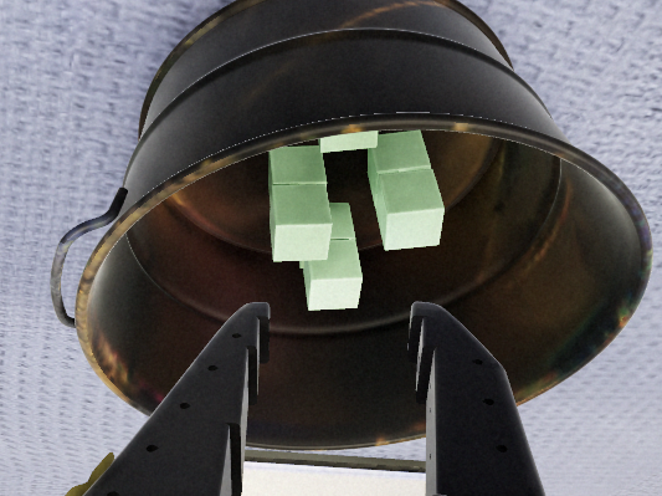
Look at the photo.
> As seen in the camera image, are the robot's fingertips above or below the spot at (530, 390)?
Above.
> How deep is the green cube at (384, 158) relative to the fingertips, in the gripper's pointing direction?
Approx. 0.127 meters.
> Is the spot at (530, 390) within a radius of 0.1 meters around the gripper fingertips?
Nope
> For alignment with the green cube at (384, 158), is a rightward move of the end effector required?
Yep
